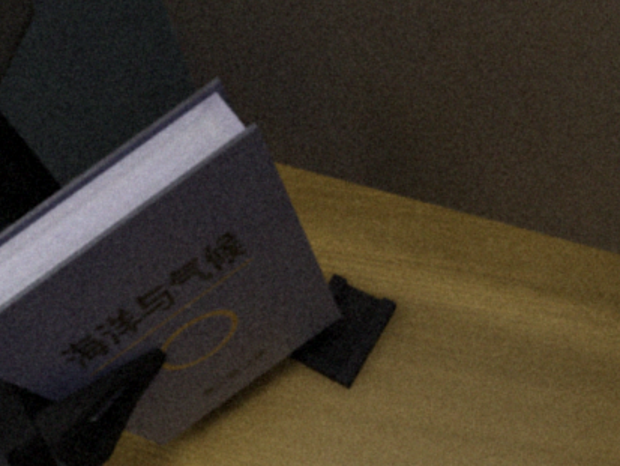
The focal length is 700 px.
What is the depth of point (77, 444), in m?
0.401
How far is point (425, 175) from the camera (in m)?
0.429
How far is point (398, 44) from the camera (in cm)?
33.8
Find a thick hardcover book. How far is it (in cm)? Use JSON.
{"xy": [122, 257], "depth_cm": 32.0}
